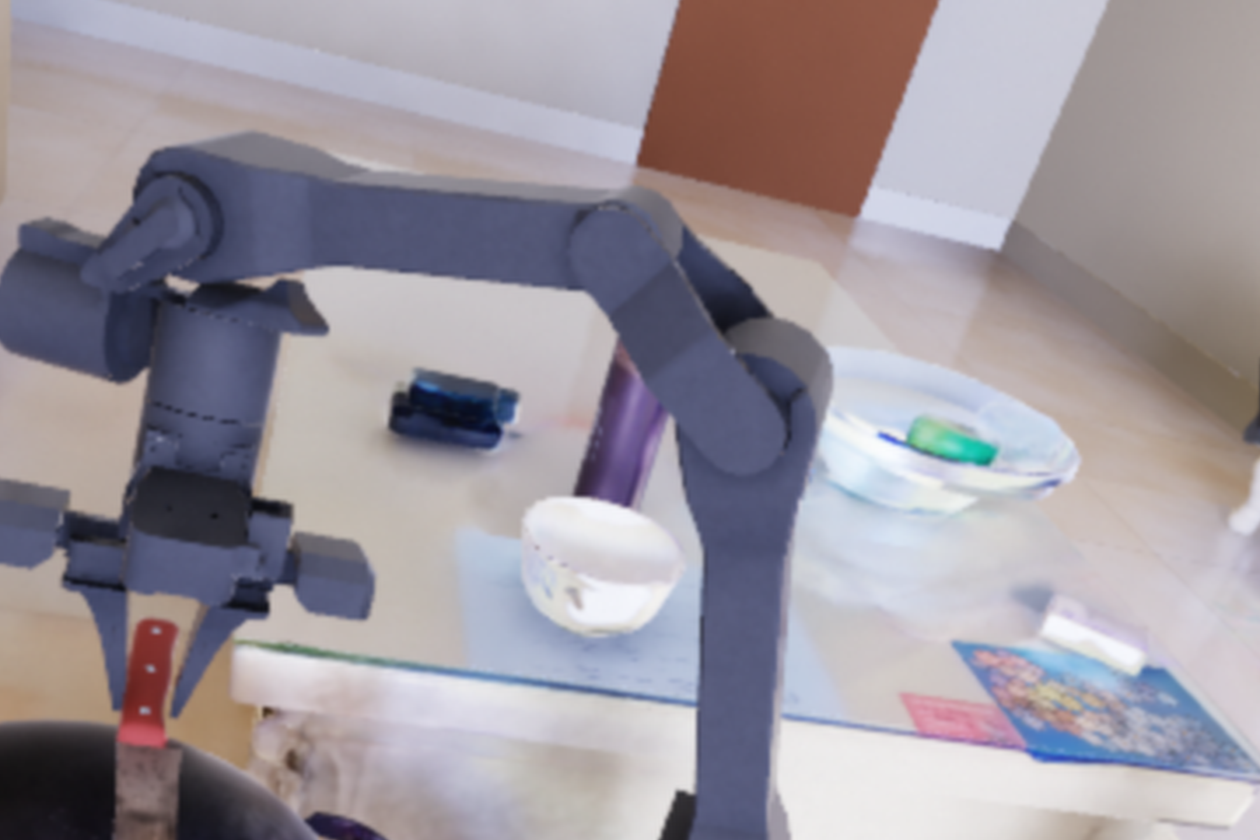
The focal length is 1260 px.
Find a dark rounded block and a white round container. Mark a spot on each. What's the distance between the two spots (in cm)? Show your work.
Dark rounded block: at (449, 414), depth ≈ 118.1 cm
White round container: at (593, 565), depth ≈ 101.8 cm
Offset across the image ≈ 19.3 cm
Depth offset = 118.1 − 101.8 = 16.3 cm
Straight-line distance = √(offset across the image² + depth offset²) = √(19.3² + 16.3²) = 25.3 cm
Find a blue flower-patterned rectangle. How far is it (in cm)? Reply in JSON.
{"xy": [1156, 722], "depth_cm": 107.2}
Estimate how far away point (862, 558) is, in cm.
120.9
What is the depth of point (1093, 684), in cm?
110.4
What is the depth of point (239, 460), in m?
0.578
